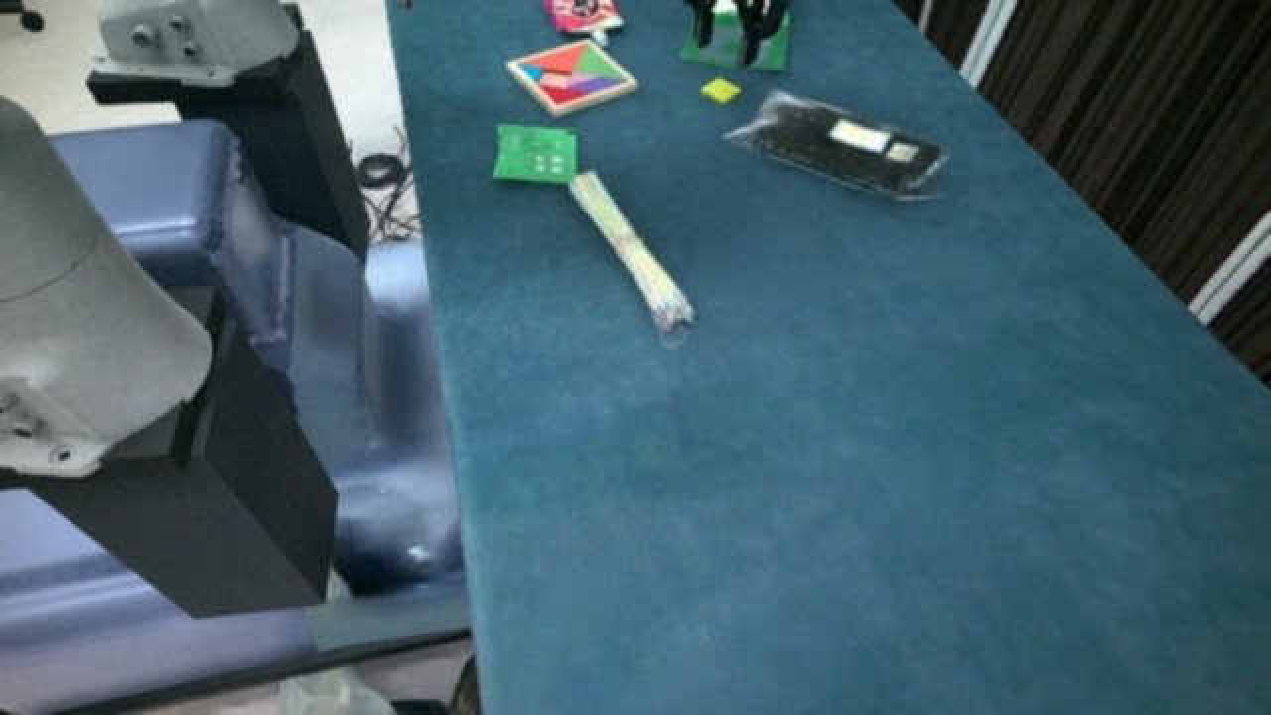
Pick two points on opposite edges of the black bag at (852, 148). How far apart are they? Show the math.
True size ~ 21.2 cm
Opposite edges: (755, 119), (937, 175)
Size in pixels = sqrt((937 - 755)**2 + (175 - 119)**2) = 190 px
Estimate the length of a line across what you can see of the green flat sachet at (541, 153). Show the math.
True size ~ 8.1 cm
Opposite edges: (500, 151), (575, 156)
Size in pixels = sqrt((575 - 500)**2 + (156 - 151)**2) = 75 px
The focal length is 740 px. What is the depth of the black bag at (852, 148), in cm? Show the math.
Distance from the camera = focal length * true size / size in pixels = 740 * 21.2 / 190 = 82.6 cm
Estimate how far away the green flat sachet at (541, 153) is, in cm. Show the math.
Distance from the camera = focal length * true size / size in pixels = 740 * 8.1 / 75 = 79.9 cm
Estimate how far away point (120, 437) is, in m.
0.548
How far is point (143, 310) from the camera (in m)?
0.535
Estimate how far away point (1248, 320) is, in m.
0.909
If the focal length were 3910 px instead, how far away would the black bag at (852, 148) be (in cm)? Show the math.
Distance from the camera = focal length * true size / size in pixels = 3910 * 21.2 / 190 = 436.3 cm
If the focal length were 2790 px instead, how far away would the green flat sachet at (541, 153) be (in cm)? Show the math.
Distance from the camera = focal length * true size / size in pixels = 2790 * 8.1 / 75 = 301.3 cm
